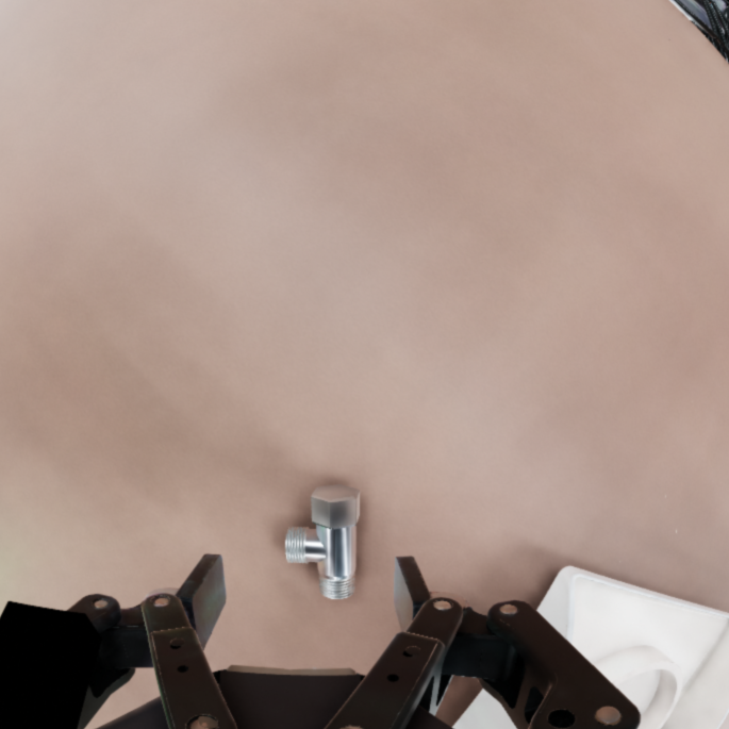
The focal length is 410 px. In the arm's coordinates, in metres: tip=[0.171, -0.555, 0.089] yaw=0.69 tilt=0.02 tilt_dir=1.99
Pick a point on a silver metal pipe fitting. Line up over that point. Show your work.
Silver metal pipe fitting: at (336, 527)
Going straight down, the gripper lands at: (315, 534)
Error right in the picture ≈ 0.010 m
Error up in the picture ≈ 0.007 m
Picture right, in the arm's axes = (cos(yaw), sin(yaw)) = (cos(0.69), sin(0.69)) = (0.771, 0.637)
Picture up, in the arm's axes = (-sin(yaw), cos(yaw)) = (-0.637, 0.771)
Move = error right × picture right + error up × picture up = 0.010 × (0.771, 0.637) + 0.007 × (-0.637, 0.771) = (0.003, 0.012) m
New position = tip + move = (0.171, -0.555) + (0.003, 0.012) = (0.174, -0.543) m
Distance to move = √(0.003² + 0.012²) = 0.012 m
Lined up already (within 0.02 m)? 0.012 < 0.02, so yes
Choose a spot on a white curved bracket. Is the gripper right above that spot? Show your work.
White curved bracket: at (656, 716)
Going straight down, the gripper lands at: (315, 534)
Error right in the picture ≈ 0.279 m
Error up in the picture ≈ -0.202 m
Picture right, in the arm's axes = (cos(yaw), sin(yaw)) = (cos(0.69), sin(0.69)) = (0.771, 0.637)
Picture up, in the arm's axes = (-sin(yaw), cos(yaw)) = (-0.637, 0.771)
Move = error right × picture right + error up × picture up = 0.279 × (0.771, 0.637) + (-0.202) × (-0.637, 0.771) = (0.344, 0.022) m
New position = tip + move = (0.171, -0.555) + (0.344, 0.022) = (0.515, -0.533) m
Distance to move = √(0.344² + 0.022²) = 0.345 m
Lined up (within 0.02 m)? 0.345 ≥ 0.02, so no
